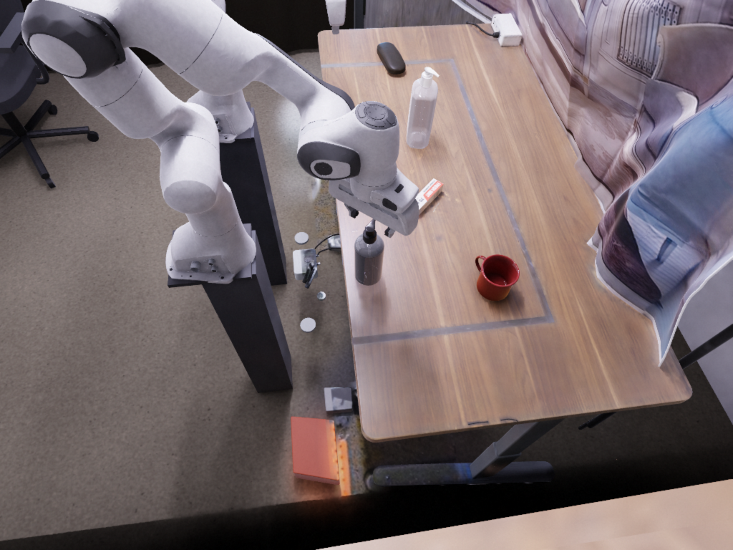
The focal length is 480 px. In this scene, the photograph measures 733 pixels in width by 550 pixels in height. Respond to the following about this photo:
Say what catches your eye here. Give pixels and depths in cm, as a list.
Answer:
- dispenser bottle (421, 114): 134.9 cm
- black case (391, 53): 165.7 cm
- red cup (490, 287): 114.4 cm
- white power socket box (505, 32): 173.0 cm

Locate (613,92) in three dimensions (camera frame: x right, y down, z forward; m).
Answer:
(0.611, -0.452, 1.192)

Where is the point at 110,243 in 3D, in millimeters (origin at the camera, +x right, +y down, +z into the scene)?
(-1230, -150, 2316)

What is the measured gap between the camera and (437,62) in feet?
5.58

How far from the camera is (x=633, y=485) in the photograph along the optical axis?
178.8cm

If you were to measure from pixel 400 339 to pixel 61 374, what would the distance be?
1.58 meters

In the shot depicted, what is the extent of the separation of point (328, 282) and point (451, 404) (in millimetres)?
1257

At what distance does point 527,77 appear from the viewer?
1665 mm

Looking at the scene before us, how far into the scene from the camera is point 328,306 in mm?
2159

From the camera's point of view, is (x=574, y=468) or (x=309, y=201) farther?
(x=309, y=201)

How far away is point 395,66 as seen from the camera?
1.63m

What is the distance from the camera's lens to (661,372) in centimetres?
109.8

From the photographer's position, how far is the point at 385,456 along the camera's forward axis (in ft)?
5.98

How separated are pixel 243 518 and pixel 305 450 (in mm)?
314

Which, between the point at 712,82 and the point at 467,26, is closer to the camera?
the point at 712,82

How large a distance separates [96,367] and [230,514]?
83.6 centimetres

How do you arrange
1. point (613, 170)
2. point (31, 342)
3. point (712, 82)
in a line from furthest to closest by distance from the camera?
point (31, 342)
point (613, 170)
point (712, 82)

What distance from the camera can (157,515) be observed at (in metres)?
1.70
